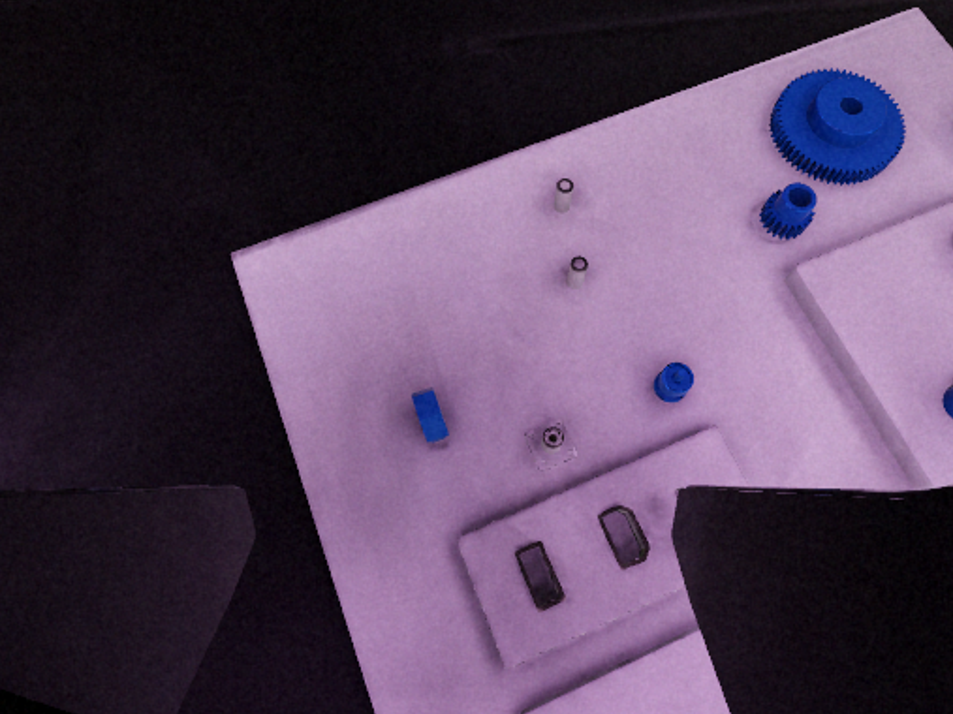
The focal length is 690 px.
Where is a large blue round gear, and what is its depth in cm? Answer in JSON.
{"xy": [861, 139], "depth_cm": 32.4}
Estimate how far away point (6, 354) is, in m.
0.311
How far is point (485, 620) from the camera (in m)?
0.265
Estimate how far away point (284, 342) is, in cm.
30.5
